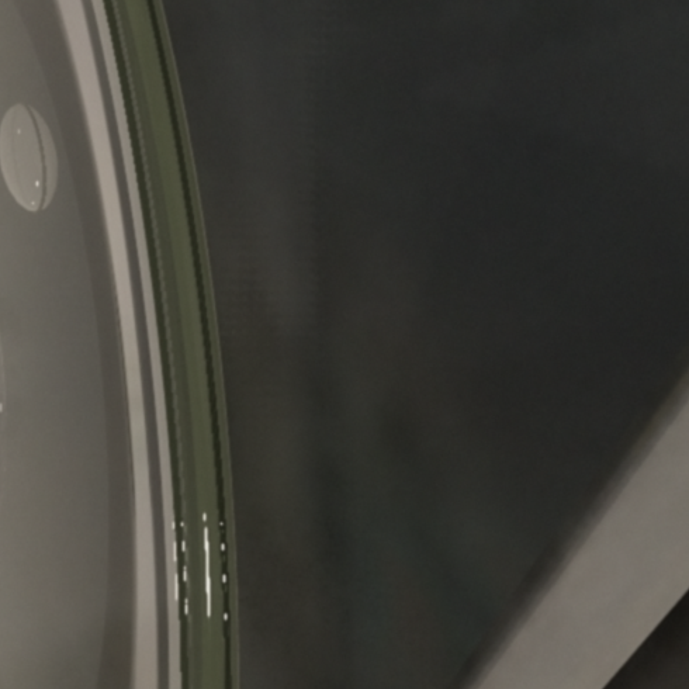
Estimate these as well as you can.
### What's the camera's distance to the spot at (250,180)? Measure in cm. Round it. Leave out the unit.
10

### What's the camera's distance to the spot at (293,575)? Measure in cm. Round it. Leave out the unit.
10

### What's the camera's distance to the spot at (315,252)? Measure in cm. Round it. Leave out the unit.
9

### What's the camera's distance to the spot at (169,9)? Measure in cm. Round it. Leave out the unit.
11

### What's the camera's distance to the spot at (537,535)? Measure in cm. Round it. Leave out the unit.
7

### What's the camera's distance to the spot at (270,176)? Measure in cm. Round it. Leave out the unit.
9

